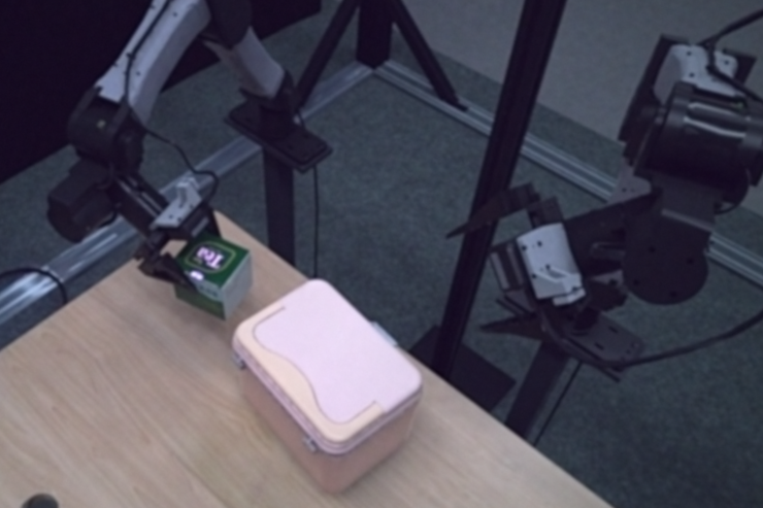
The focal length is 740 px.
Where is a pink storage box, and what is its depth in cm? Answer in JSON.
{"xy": [314, 342], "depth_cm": 91.4}
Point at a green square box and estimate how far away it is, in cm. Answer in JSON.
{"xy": [212, 275], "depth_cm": 95.7}
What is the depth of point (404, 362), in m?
0.895
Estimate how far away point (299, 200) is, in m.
2.112
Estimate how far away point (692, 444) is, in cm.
163.5
